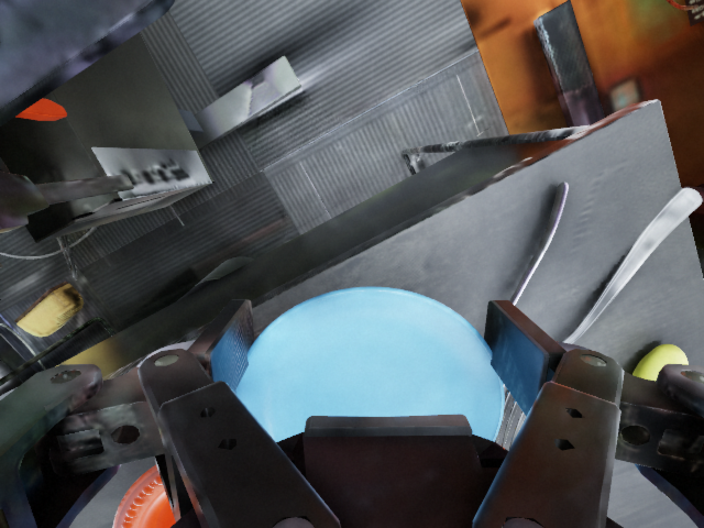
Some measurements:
<question>Is it the surface at (113, 330) or the silver fork at (680, 200) that's closer to the camera? Return JSON.</question>
<answer>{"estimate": "silver fork at (680, 200)"}</answer>
<question>Is it the surface at (677, 426) or the silver utensil at (558, 202) that's closer to the camera? Return JSON.</question>
<answer>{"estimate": "surface at (677, 426)"}</answer>
<question>Is it the surface at (155, 493) or the surface at (161, 121) that's closer to the camera? Return JSON.</question>
<answer>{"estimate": "surface at (155, 493)"}</answer>
<question>Is it the surface at (281, 194) or the surface at (85, 114) that's closer to the camera? Return JSON.</question>
<answer>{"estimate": "surface at (85, 114)"}</answer>
<question>depth from camera for the surface at (78, 341)
(Unit: inches) Return JSON.</question>
<answer>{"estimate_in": 41.7}</answer>
<question>How far off is the silver fork at (680, 200) from the silver utensil at (558, 202), in inches? Return JSON.</question>
<answer>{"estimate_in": 3.0}</answer>
